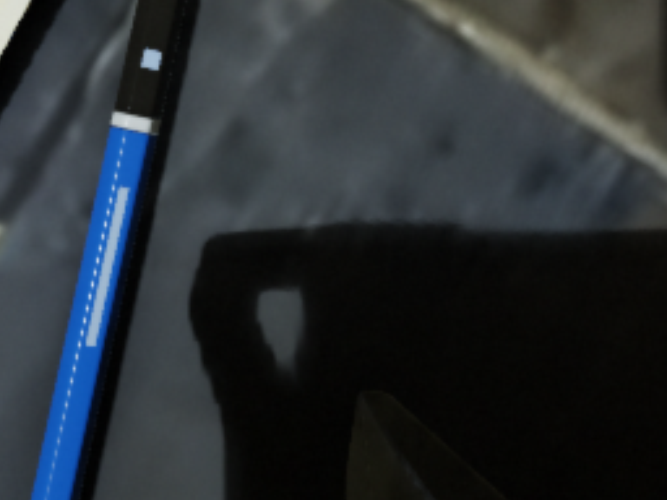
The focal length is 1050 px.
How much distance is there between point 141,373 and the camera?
184 mm

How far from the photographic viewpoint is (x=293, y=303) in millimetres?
189

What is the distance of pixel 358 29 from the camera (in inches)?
7.25

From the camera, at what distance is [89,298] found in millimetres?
172

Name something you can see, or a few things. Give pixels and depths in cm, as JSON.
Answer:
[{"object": "blue pen", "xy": [79, 391], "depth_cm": 17.4}]

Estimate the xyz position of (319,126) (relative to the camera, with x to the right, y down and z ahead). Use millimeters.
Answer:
(-3, -22, 185)

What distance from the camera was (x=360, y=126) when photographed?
0.613 feet

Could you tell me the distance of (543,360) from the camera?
20.3cm

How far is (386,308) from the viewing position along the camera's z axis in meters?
0.193

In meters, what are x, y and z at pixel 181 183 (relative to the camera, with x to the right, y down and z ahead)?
(-0.026, -0.011, 0.180)

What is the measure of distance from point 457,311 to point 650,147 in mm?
46

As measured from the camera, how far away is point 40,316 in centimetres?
17.7
